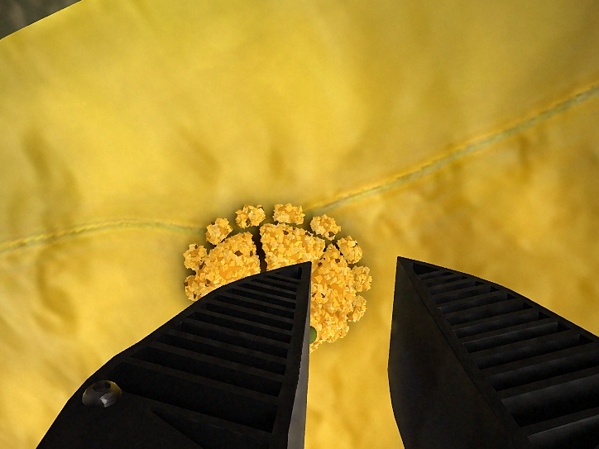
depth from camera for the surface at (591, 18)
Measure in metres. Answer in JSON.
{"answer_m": 0.147}
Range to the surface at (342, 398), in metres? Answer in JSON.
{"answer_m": 0.212}
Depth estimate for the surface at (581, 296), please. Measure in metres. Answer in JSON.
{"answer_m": 0.176}
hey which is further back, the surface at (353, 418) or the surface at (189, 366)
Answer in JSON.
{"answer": "surface at (353, 418)"}
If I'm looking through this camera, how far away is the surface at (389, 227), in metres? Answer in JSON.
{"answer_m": 0.191}
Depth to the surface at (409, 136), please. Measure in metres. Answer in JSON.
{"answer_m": 0.173}
